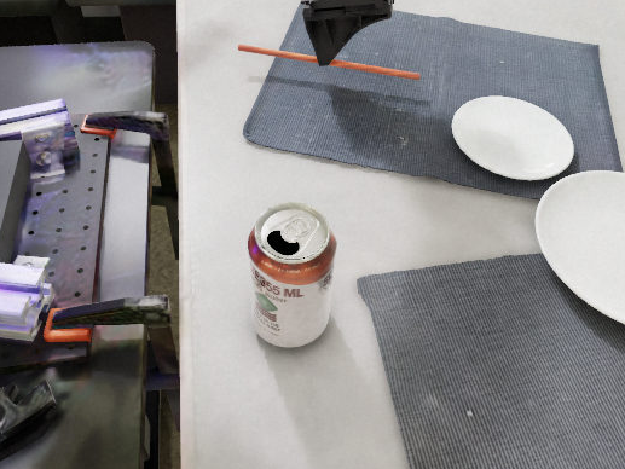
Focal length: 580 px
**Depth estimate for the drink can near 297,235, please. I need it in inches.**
16.8

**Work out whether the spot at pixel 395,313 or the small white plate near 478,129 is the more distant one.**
small white plate near 478,129

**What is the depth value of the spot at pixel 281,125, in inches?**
26.2

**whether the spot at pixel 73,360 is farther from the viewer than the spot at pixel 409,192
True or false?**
False

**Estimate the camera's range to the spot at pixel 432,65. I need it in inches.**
29.6

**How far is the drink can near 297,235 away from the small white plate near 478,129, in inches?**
13.5

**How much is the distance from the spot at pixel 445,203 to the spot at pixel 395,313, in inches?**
5.8

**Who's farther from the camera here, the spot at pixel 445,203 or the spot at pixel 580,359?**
spot at pixel 445,203

